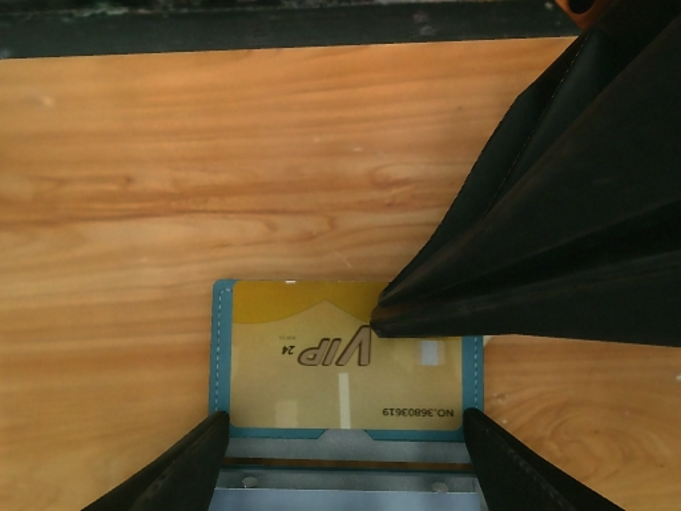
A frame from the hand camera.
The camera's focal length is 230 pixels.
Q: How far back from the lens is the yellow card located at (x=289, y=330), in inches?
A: 3.4 in
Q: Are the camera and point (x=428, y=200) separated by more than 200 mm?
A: nope
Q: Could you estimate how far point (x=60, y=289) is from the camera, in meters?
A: 0.092 m
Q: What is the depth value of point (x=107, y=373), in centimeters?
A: 9.1 cm
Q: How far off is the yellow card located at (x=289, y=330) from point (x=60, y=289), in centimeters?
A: 9.5 cm
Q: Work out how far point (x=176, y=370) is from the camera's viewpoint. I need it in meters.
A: 0.091 m
